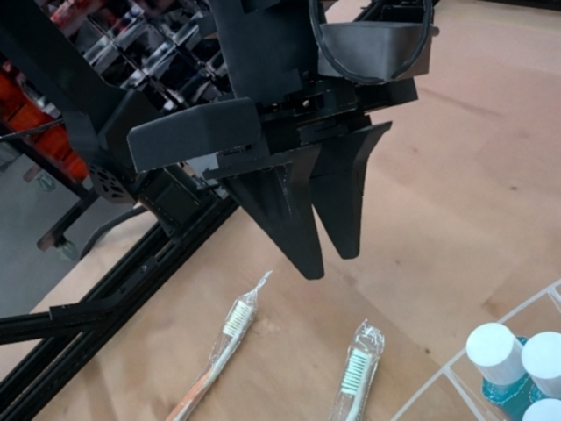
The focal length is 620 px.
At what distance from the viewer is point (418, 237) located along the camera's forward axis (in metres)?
0.481

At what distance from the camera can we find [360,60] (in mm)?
271

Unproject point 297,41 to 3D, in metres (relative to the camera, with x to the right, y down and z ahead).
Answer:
(0.008, -0.081, 0.299)

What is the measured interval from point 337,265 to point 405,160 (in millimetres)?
114

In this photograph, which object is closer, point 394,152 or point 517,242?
point 517,242

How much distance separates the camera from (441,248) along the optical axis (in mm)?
461

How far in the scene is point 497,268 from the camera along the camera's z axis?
1.380 feet

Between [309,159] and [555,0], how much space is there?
0.374 m

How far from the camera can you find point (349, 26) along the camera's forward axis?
0.271m

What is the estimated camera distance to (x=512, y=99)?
51.2cm

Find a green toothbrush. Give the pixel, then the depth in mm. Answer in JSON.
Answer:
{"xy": [355, 390], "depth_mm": 411}

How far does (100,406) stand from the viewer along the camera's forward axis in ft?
1.948

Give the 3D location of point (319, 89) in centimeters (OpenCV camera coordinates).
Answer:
(1.9, -5.8, 29.9)

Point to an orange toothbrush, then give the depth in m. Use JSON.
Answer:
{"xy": [182, 410], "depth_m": 0.499}

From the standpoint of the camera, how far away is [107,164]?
574 mm

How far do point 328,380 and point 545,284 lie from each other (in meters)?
0.163

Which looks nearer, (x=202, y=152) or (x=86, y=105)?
(x=202, y=152)

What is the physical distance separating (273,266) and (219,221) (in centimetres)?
11.4

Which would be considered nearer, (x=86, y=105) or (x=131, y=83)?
(x=86, y=105)
